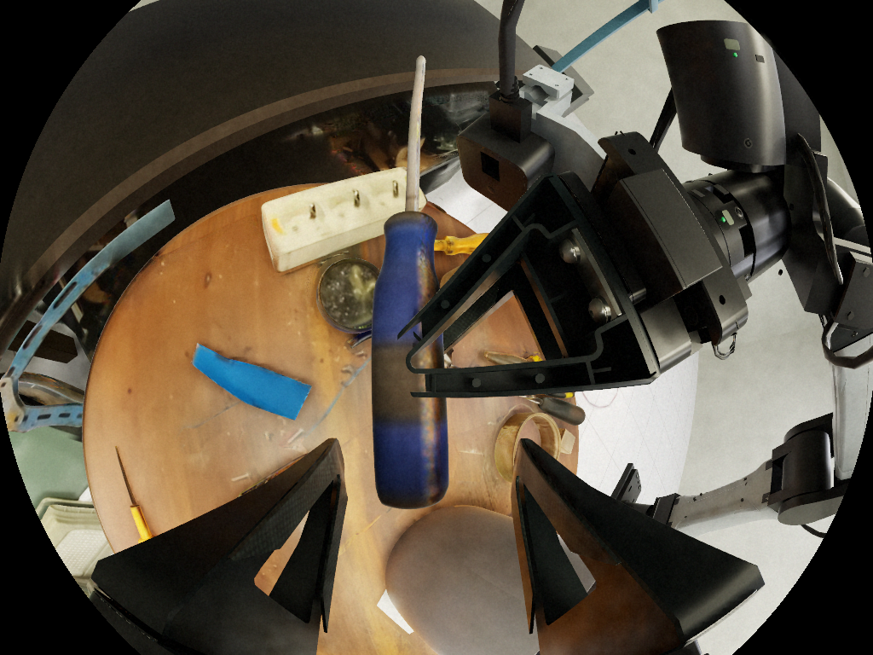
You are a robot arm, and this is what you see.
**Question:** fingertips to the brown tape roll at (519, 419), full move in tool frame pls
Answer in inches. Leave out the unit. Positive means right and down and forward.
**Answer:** 3.9, 5.6, 7.4

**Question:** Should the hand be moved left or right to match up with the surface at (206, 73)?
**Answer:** left

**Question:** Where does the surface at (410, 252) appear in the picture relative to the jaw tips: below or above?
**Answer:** Above.

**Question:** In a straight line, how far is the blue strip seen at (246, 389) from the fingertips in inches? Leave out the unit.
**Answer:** 7.3

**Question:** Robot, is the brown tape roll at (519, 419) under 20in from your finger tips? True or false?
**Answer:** True.

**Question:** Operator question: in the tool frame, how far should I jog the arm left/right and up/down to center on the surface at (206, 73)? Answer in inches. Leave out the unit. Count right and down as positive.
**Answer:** -9.4, -10.1

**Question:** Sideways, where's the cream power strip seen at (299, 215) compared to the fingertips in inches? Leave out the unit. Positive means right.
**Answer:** -4.2

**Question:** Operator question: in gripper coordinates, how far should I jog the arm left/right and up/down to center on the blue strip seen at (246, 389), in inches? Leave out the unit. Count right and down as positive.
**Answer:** -5.7, 1.9

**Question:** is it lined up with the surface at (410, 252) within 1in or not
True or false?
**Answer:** False.

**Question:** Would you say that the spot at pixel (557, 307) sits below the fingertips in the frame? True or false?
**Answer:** False.

